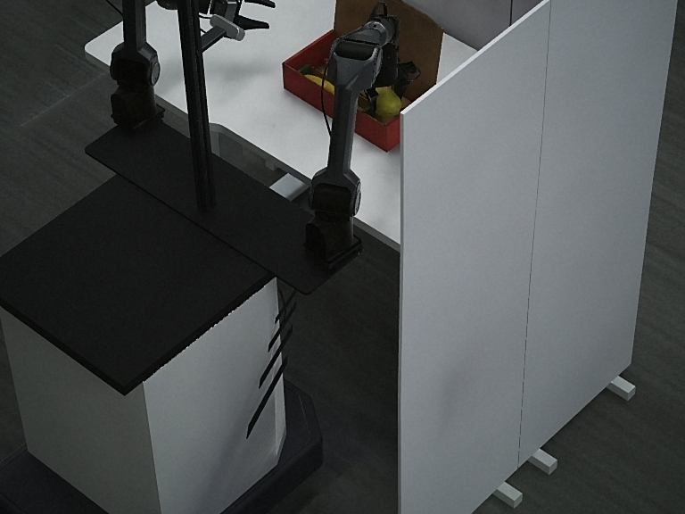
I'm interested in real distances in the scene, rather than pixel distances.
A straight line from the spot at pixel (x=284, y=257) to the spot at pixel (x=144, y=89) would be 0.5 m long.
The camera sees the spot at pixel (x=129, y=149) at a depth of 4.4 m.
The estimated distance from the spot at pixel (x=233, y=153) to the spot at pixel (x=500, y=131) is 1.4 m.
The spot at pixel (x=144, y=89) is at a depth of 4.4 m.
The actual distance between the spot at pixel (x=129, y=149) and the spot at pixel (x=377, y=61) is close to 0.7 m.
The z-distance from the camera to the spot at pixel (x=233, y=153) is 5.1 m.
The estimated depth of the spot at pixel (x=377, y=61) from the camera is 4.0 m.
Of the two, the spot at pixel (x=397, y=317) and the spot at pixel (x=500, y=131), the farther is the spot at pixel (x=397, y=317).
